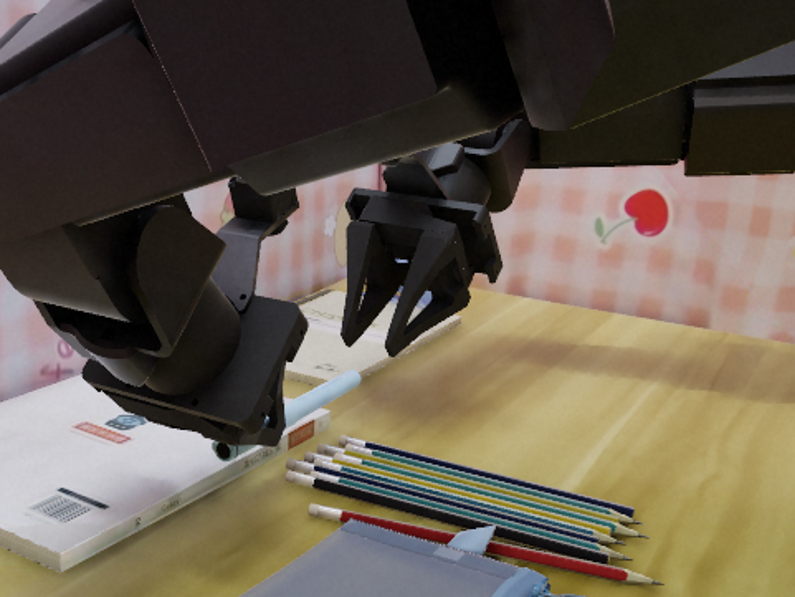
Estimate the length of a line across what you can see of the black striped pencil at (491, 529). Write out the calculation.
Actual size ≈ 18.8 cm
Endpoints: (286, 475), (607, 560)
Size in pixels = √((607 - 286)² + (560 - 475)²) = 332 px
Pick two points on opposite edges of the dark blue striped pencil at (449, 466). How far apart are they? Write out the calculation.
Actual size ≈ 18.8 cm
Endpoints: (339, 439), (634, 513)
Size in pixels = √((634 - 339)² + (513 - 439)²) = 304 px
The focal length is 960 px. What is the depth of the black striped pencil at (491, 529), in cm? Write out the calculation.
Distance from the camera = focal length × actual size / size in pixels = 960 × 18.8 / 332 = 54.4 cm
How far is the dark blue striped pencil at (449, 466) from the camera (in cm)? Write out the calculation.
Distance from the camera = focal length × actual size / size in pixels = 960 × 18.8 / 304 = 59.4 cm
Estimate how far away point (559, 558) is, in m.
0.490
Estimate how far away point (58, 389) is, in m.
0.651
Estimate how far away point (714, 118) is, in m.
0.652
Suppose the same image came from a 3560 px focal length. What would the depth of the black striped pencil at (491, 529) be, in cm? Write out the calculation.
Distance from the camera = focal length × actual size / size in pixels = 3560 × 18.8 / 332 = 201.6 cm
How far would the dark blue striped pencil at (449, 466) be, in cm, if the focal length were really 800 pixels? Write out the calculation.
Distance from the camera = focal length × actual size / size in pixels = 800 × 18.8 / 304 = 49.5 cm
